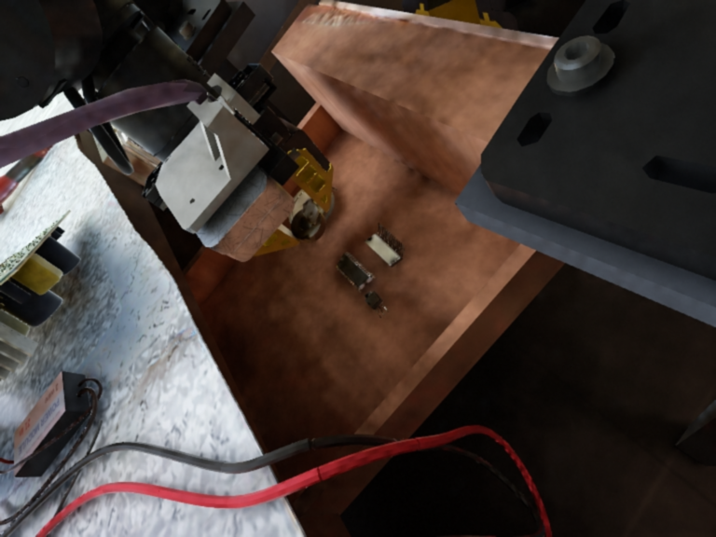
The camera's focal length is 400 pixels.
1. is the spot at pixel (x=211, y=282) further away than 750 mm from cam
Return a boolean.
false
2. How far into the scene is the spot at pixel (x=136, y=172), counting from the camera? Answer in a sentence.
The spot at pixel (x=136, y=172) is at a depth of 463 mm.
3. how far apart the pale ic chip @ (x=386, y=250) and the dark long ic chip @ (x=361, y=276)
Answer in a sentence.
The pale ic chip @ (x=386, y=250) and the dark long ic chip @ (x=361, y=276) sit about 25 mm from each other.
